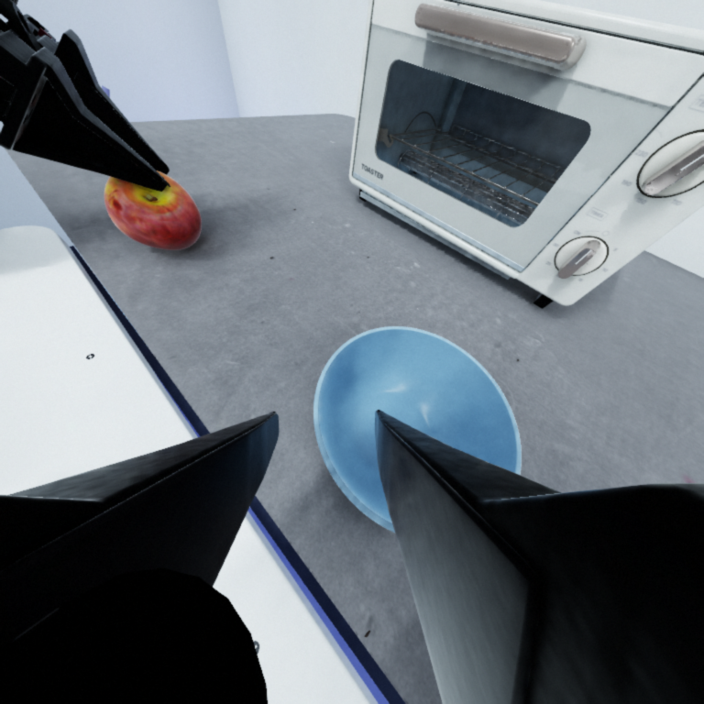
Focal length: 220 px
Of the two, the apple @ (144, 211) and the spot at pixel (652, 370), the one nearest the camera is the apple @ (144, 211).
Of the two, the spot at pixel (235, 612) and the spot at pixel (216, 540), the one nearest the camera is the spot at pixel (235, 612).
The spot at pixel (81, 137) has a depth from the camera of 165 millimeters.
In camera coordinates, the spot at pixel (624, 475) has a depth of 186 millimeters.
